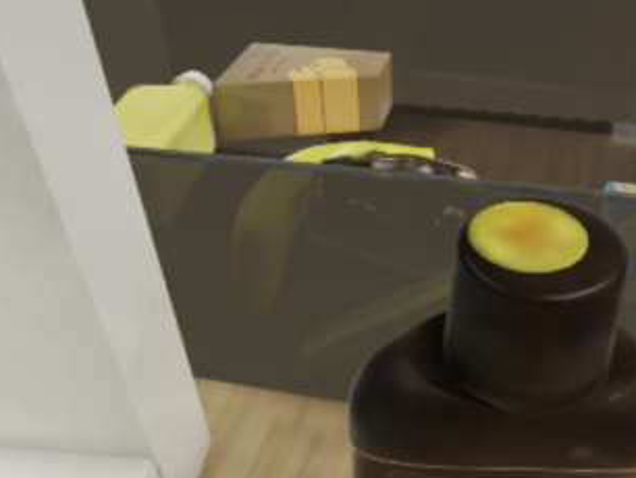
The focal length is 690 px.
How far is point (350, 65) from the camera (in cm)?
45.5
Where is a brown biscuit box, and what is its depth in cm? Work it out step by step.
Pixel: (244, 111)
Endpoints: (212, 94), (390, 81)
Size in pixels = sqrt((390 - 212)**2 + (94 - 81)**2) = 178 px
True size ~ 11.7 cm
Distance = focal length * true size / size in pixels = 690 * 11.7 / 178 = 45.4 cm
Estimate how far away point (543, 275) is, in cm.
11.0
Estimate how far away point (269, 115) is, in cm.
45.2
